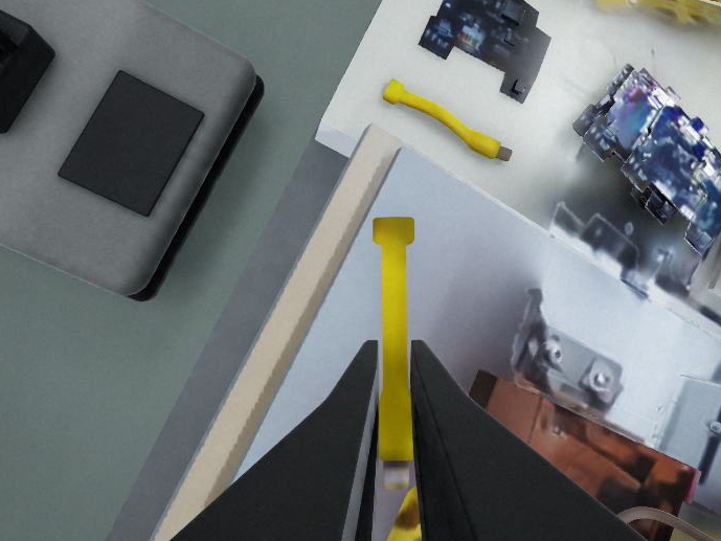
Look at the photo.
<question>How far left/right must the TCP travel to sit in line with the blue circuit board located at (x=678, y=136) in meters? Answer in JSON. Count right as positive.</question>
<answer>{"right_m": 0.139}</answer>
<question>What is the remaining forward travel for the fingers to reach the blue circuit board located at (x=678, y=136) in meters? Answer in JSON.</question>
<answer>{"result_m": 0.136}</answer>
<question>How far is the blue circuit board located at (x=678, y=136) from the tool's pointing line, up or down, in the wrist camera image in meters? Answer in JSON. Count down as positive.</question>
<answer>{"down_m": -0.022}</answer>
